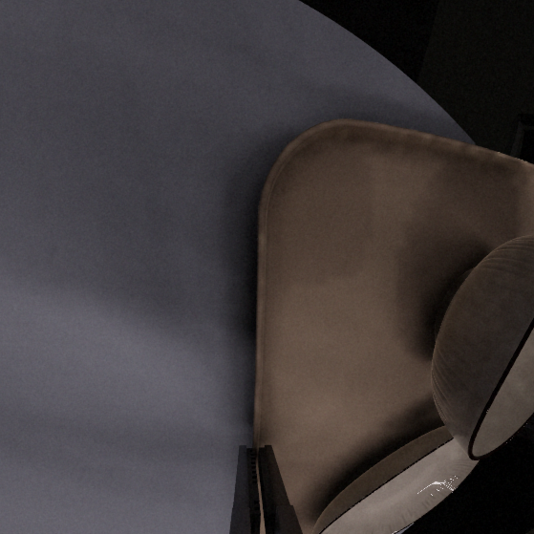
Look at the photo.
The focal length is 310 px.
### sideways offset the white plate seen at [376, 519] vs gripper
12.7 centimetres to the right

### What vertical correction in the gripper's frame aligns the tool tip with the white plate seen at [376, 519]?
14.7 centimetres down

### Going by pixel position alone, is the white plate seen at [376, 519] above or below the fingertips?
below

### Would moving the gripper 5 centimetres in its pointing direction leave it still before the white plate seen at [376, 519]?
yes

